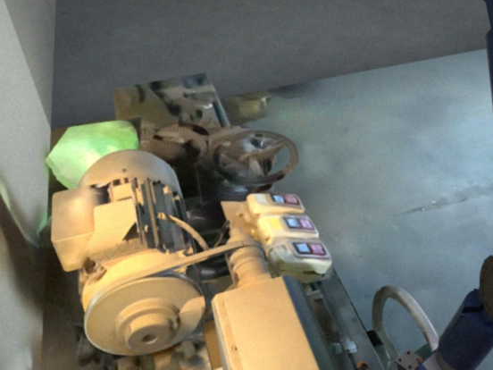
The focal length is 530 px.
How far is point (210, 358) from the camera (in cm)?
81.0
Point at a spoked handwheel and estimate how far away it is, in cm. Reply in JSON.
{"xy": [256, 174], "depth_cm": 143.7}
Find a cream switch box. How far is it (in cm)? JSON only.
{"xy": [254, 201], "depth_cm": 93.9}
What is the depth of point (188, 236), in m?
0.83
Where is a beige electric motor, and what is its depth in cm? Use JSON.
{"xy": [161, 300], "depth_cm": 74.3}
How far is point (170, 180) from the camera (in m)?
0.93
